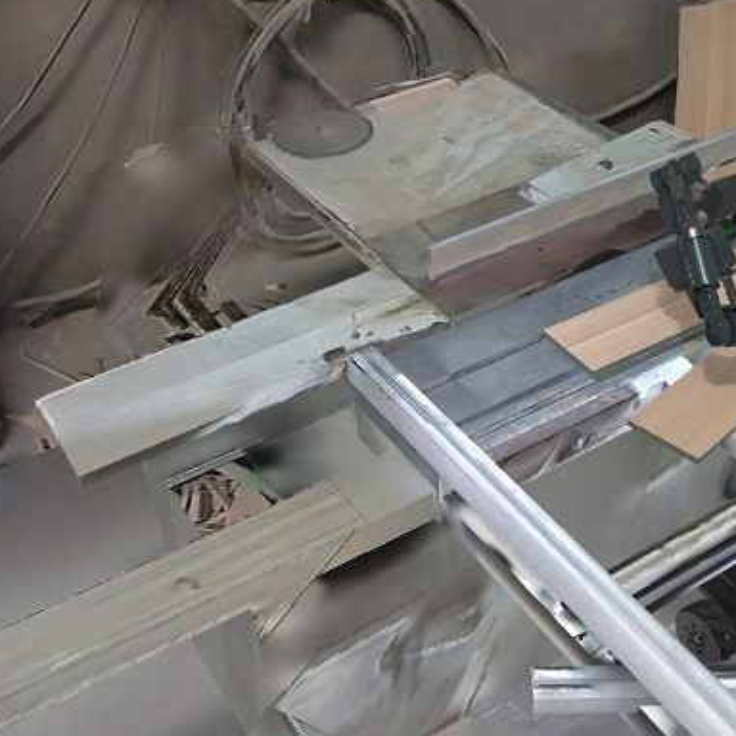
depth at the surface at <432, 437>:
6 feet.
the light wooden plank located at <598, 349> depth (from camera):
7 feet.
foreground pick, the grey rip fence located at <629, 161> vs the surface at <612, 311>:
The surface at <612, 311>.
